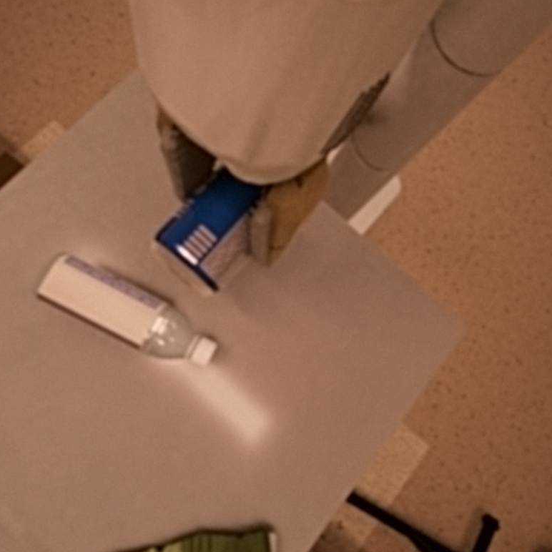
Question: How much farther into the scene does the spot at pixel column 475, row 156 lie than the clear plastic bottle at column 89, row 295?
Answer: Estimated 143.1 centimeters.

Question: distance camera the spot at pixel column 459, row 479
Answer: I'd say 121.4 centimeters.

Question: In terms of depth, which comes first from the camera: the spot at pixel column 393, row 427 or the spot at pixel column 53, row 336?
Answer: The closer one is the spot at pixel column 53, row 336.

Question: Which of these two is further from the camera: the spot at pixel column 355, row 349, the spot at pixel column 120, row 56?
Answer: Looks like the spot at pixel column 120, row 56.

Question: Can you estimate how far the clear plastic bottle at column 89, row 295 is from the spot at pixel column 120, row 56?
Answer: It comes to 172.2 centimeters.

Question: Straight-line distance, the spot at pixel column 475, row 156 to the spot at pixel column 53, row 336?
Answer: I'd say 208.6 centimeters.

Question: How far into the scene is the spot at pixel column 33, row 339, counting from the camera?
Answer: Around 25.0 centimeters.

Question: Can you estimate how far the spot at pixel column 355, row 349 is from the spot at pixel column 393, row 427?
Answer: The distance is about 11.3 centimeters.

